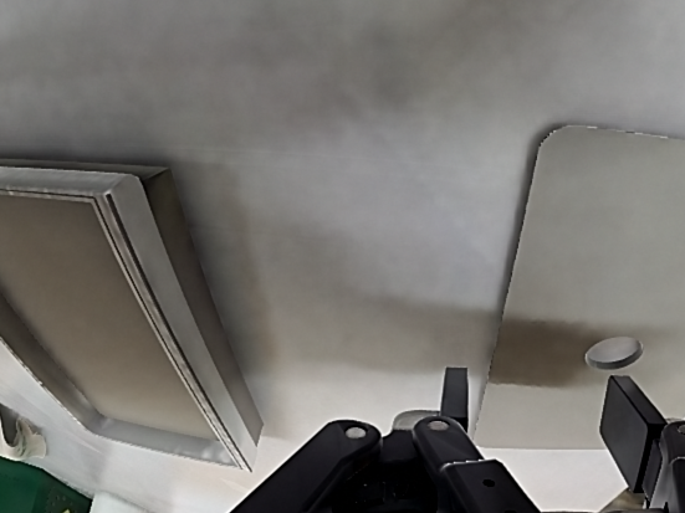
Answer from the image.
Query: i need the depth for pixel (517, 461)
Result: 241mm
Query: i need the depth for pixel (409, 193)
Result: 124mm
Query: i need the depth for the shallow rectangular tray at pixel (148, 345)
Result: 182mm
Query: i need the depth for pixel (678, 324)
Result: 136mm
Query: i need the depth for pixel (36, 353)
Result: 204mm
